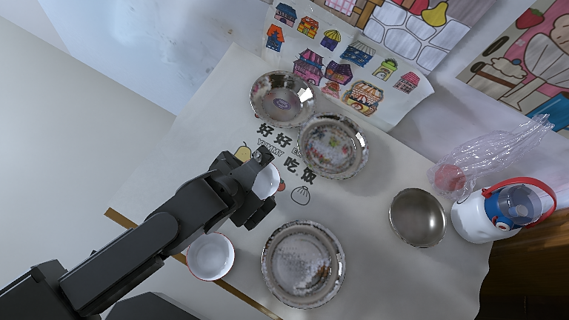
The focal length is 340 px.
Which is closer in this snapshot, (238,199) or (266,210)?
(238,199)

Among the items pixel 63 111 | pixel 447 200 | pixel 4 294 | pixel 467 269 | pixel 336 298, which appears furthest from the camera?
pixel 63 111

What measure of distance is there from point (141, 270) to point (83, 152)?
104.0 cm

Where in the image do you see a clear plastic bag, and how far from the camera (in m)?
(476,163), 0.636 m

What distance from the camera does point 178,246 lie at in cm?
45.4

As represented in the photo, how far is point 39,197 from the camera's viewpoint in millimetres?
1197

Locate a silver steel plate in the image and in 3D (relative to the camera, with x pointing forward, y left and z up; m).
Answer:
(340, 141), at (0.778, -0.127, 0.043)

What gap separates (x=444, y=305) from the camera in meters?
0.68

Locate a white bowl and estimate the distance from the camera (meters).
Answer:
[201,260], 0.631 meters

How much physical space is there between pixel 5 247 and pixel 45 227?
12.5 cm

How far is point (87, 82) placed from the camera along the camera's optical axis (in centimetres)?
138.7

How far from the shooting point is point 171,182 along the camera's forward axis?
0.68 metres

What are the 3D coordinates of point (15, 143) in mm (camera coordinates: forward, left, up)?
(1251, 982, 61)

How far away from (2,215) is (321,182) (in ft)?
3.68

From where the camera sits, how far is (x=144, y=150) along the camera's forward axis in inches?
52.08

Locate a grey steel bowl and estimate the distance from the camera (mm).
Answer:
(412, 209), 741 mm

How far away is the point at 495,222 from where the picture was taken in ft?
2.14

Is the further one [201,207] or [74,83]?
[74,83]

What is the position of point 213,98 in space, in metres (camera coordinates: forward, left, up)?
(0.766, 0.159, 0.136)

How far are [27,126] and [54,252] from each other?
498 mm

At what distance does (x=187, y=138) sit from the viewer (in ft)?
2.37
